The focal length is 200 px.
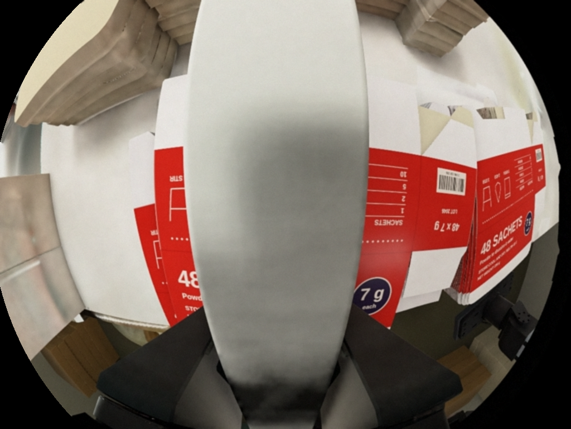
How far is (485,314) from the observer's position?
242mm

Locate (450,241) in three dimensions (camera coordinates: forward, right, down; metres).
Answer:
(0.157, 0.167, 0.027)

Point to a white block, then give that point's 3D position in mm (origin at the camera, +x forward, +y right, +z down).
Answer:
(296,253), at (31, 2, 6)

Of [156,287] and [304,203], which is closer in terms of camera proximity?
[304,203]

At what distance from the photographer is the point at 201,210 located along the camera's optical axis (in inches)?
1.15

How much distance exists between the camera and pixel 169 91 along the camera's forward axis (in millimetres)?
128

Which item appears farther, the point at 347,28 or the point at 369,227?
the point at 369,227

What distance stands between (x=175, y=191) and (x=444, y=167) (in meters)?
0.24

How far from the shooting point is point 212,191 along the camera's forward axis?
29mm

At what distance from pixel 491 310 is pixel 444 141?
1.298 ft

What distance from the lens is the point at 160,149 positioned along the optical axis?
5.42 inches

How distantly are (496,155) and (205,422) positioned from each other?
329 millimetres

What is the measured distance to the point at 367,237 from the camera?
154 millimetres

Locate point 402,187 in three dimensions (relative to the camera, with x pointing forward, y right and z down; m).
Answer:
(0.147, 0.097, -0.022)

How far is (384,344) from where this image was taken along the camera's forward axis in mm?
38

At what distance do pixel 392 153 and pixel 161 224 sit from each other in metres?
0.20

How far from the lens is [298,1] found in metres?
0.02

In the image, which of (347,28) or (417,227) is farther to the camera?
(417,227)
